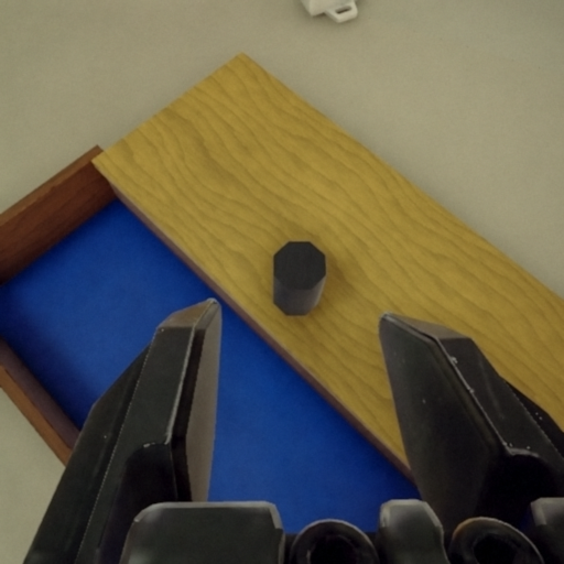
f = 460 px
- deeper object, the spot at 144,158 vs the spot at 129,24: The spot at 129,24.
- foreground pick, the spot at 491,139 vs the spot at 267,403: The spot at 267,403.
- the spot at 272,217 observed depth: 15 cm.
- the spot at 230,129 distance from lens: 17 cm.
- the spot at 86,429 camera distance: 7 cm.
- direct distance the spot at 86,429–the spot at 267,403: 10 cm.
